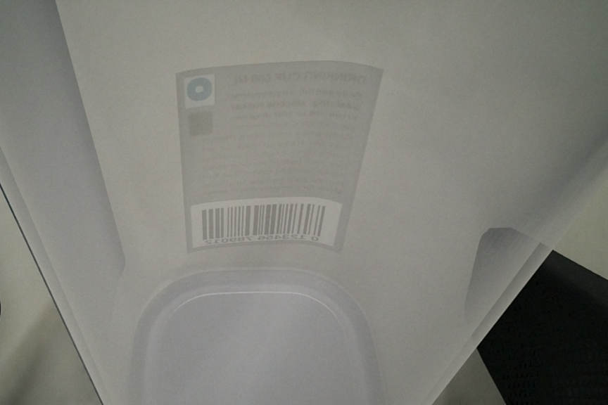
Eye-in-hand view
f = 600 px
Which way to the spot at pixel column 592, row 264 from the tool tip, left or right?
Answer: right
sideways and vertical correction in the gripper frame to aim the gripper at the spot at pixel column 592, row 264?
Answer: right by 101 millimeters, down by 24 millimeters
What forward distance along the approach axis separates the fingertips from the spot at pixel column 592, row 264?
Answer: 34 millimeters
